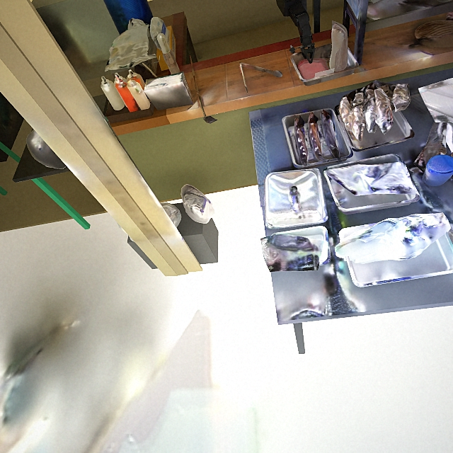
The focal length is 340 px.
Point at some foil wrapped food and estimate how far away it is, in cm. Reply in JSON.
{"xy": [357, 120], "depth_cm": 176.8}
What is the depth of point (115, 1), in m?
2.429
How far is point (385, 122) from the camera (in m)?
1.682
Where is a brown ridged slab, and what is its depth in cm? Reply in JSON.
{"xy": [434, 38], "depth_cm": 192.1}
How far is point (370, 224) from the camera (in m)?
1.468
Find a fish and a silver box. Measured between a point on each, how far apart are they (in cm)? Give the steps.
Fish: pixel (328, 122), depth ≈ 183.8 cm
Silver box: pixel (178, 88), depth ≈ 198.8 cm
Gap across the image ≈ 87.2 cm
Depth gap = 198.8 − 183.8 = 15.0 cm
Distance = √(gap across the image² + depth gap²) = √(87.2² + 15.0²) = 88.5 cm
